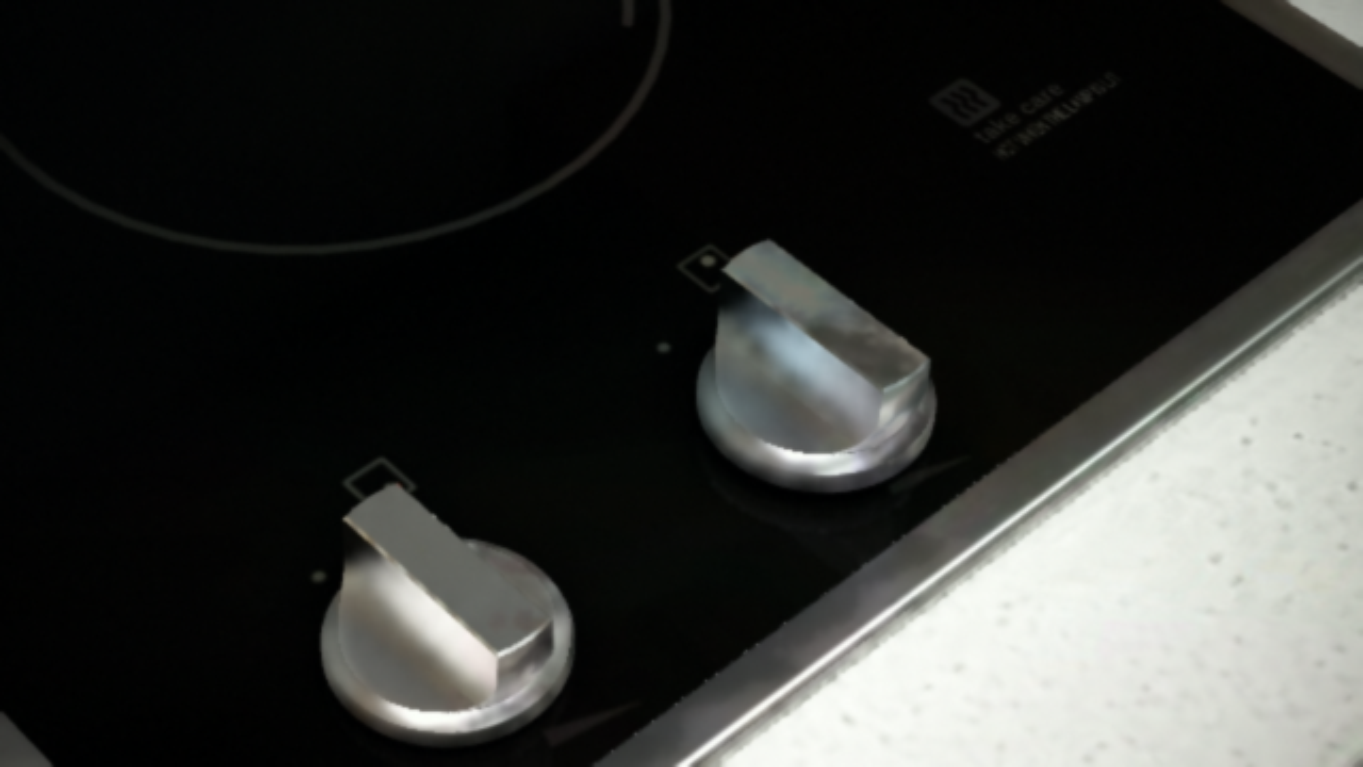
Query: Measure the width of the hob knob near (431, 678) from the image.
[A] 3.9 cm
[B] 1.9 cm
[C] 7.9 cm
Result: A
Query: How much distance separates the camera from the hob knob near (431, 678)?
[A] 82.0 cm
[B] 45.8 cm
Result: B
